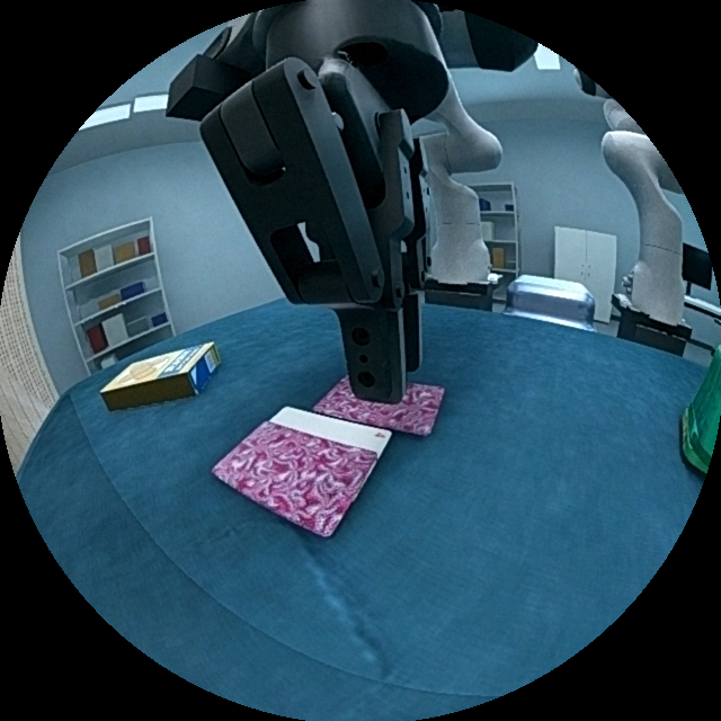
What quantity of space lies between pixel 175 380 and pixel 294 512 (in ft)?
0.635

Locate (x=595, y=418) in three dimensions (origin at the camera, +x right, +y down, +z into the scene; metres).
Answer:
(0.168, 0.042, 0.120)

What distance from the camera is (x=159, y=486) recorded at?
11.2 centimetres

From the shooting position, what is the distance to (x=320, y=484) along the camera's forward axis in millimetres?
114

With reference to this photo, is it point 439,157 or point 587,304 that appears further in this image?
point 439,157

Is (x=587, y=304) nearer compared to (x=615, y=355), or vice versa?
(x=615, y=355)

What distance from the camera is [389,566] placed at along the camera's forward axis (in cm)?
7.6

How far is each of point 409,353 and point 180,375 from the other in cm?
21.9

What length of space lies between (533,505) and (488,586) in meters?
0.046

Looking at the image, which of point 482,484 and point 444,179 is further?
point 444,179

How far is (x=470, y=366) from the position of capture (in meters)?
0.215

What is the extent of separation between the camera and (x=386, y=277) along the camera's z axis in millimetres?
69

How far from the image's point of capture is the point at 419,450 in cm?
13.5

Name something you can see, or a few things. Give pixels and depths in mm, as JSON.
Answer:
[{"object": "pink card", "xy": [256, 469], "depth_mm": 125}]

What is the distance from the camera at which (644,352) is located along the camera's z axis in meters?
0.178

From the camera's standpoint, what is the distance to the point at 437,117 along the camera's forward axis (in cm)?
34.5

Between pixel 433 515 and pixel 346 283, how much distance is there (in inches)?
4.04

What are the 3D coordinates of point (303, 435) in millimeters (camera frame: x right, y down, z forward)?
(-36, 47, 151)
